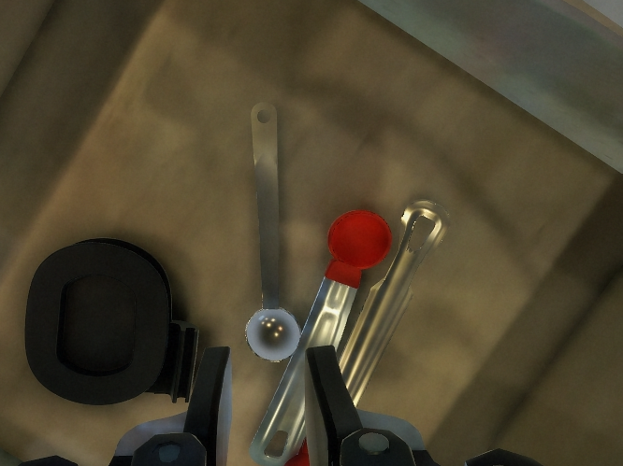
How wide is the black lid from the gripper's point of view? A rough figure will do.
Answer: about 6 centimeters
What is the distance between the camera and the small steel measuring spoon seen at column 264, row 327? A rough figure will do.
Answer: about 21 centimeters
